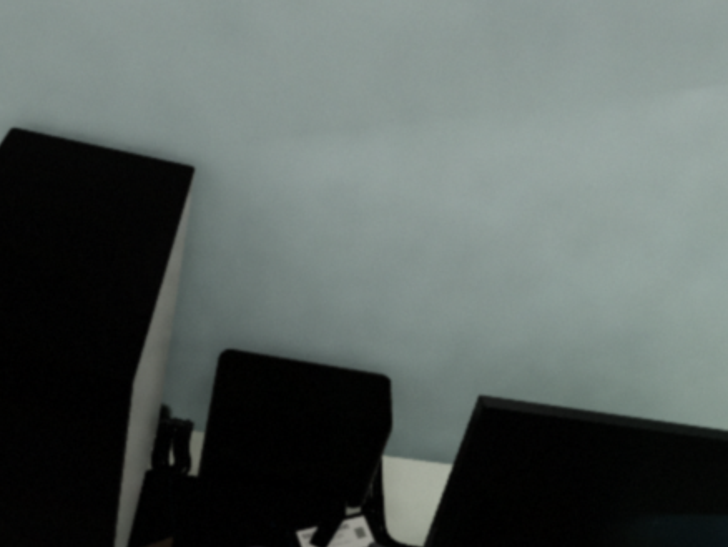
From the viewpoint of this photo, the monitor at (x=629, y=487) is 850 millimetres away.
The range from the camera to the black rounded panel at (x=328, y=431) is 963 millimetres.
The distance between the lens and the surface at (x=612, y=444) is 821 millimetres.
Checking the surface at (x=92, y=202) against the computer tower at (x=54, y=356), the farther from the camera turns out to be the surface at (x=92, y=202).
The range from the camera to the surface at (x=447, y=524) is 846 millimetres.
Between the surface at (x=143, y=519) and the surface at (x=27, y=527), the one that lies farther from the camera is the surface at (x=143, y=519).
